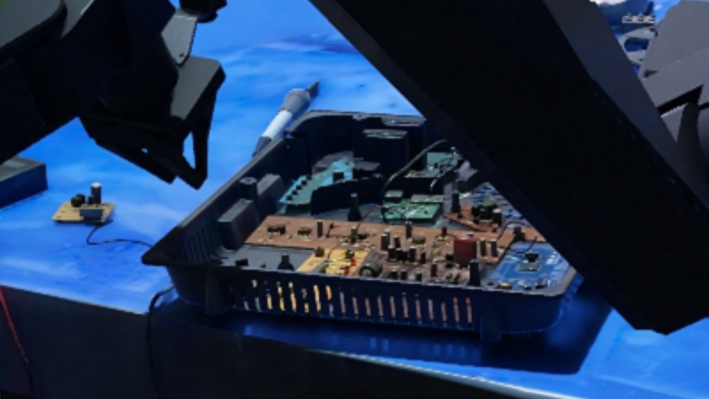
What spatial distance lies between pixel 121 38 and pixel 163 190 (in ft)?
1.259

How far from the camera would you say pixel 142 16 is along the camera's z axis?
142.7cm

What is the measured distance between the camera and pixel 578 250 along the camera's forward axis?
1097 mm

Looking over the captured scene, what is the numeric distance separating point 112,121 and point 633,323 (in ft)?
1.529

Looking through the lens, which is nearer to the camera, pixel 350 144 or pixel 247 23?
pixel 350 144

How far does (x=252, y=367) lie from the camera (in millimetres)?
1517

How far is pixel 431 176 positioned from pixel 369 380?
32.2 cm

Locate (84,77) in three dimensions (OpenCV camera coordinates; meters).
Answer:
(-0.173, -0.078, 1.400)

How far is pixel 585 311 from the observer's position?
1528 millimetres

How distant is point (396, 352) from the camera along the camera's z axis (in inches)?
58.06

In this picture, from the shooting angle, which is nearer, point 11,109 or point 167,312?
point 11,109

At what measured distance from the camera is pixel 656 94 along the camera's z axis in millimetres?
1206

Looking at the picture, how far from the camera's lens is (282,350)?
4.909ft

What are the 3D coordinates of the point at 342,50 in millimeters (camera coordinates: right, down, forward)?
(-11, -148, 2166)

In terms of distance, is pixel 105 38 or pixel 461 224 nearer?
pixel 105 38

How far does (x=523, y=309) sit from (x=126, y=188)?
0.470m

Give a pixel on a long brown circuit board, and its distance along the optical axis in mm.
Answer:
[303, 240], 1642 mm

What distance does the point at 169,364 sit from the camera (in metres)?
1.560
